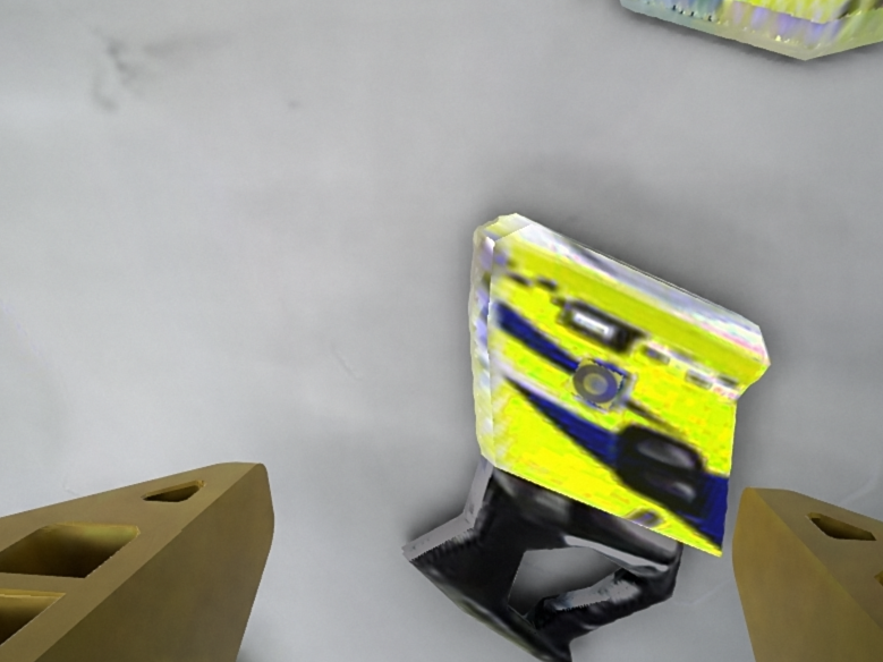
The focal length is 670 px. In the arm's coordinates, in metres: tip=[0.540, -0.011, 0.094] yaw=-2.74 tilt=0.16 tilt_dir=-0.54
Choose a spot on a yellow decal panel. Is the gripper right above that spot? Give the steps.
Yellow decal panel: at (593, 376)
Spot straight below the gripper: (512, 409)
Error right in the picture: about 0.013 m
Error up in the picture: about 0.008 m
Picture right, in the arm's axes = (cos(yaw), sin(yaw)) = (cos(-2.74), sin(-2.74)) = (-0.920, -0.391)
Picture up, in the arm's axes = (-sin(yaw), cos(yaw)) = (0.391, -0.920)
Move = error right * picture right + error up * picture up = 0.013 * (-0.920, -0.391) + 0.008 * (0.391, -0.920) = (-0.009, -0.012) m
Target = tip + move = (0.540, -0.011) + (-0.009, -0.012) = (0.531, -0.023) m
Distance to move = sqrt((-0.009)^2 + (-0.012)^2) = 0.015 m
Lined up (within 0.02 m)? 0.015 < 0.02, so yes
